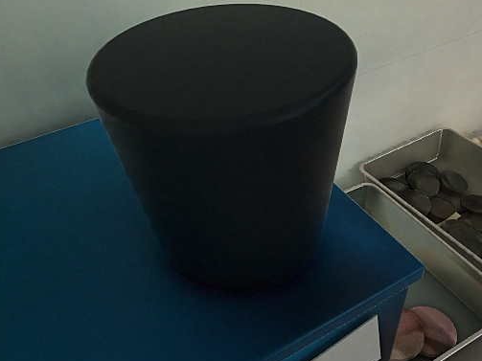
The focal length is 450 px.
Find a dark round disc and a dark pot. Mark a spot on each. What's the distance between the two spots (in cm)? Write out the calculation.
Dark round disc: at (453, 183), depth ≈ 71.4 cm
Dark pot: at (200, 129), depth ≈ 17.3 cm
Offset in the image plane ≈ 34.7 cm
Depth offset = 71.4 − 17.3 = 54.1 cm
Straight-line distance = √(offset in the image plane² + depth offset²) = √(34.7² + 54.1²) = 64.3 cm
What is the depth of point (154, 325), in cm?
25.0
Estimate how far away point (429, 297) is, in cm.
57.4
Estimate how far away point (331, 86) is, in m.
0.19
